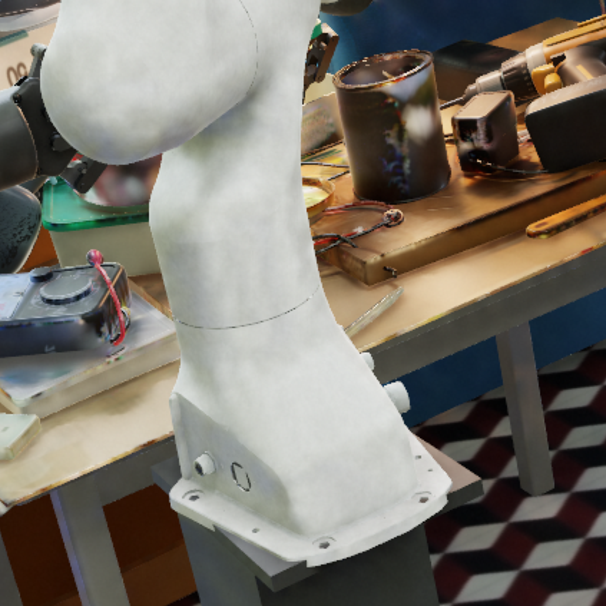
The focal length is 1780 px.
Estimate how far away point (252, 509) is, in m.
1.266
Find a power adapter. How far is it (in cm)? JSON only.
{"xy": [480, 132], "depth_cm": 169.4}
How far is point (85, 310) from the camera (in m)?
1.511
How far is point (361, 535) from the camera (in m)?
1.211
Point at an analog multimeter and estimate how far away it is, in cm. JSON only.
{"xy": [89, 307], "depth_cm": 151.5}
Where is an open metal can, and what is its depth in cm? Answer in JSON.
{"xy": [397, 89], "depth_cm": 165.1}
